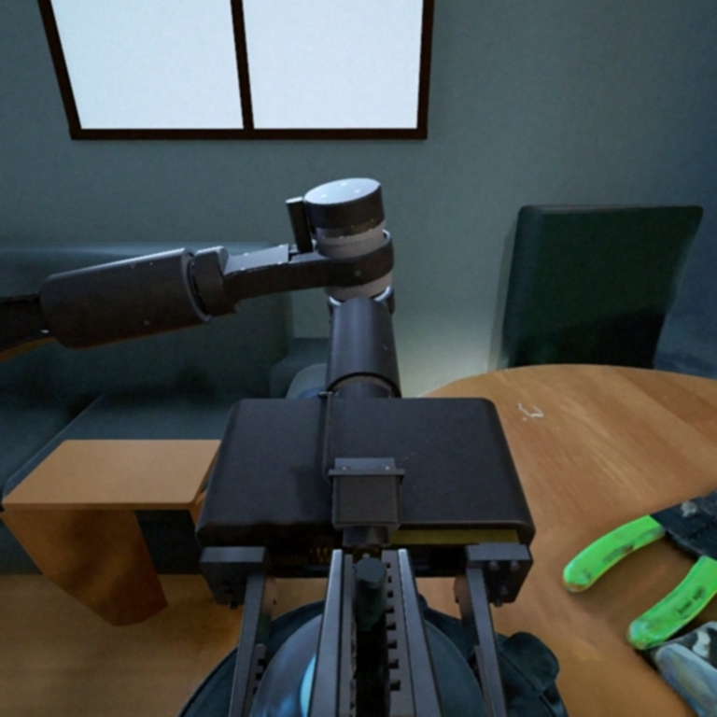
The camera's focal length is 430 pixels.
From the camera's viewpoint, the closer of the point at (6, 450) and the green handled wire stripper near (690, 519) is the green handled wire stripper near (690, 519).
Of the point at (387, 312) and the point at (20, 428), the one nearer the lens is the point at (387, 312).
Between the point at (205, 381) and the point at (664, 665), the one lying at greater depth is the point at (205, 381).
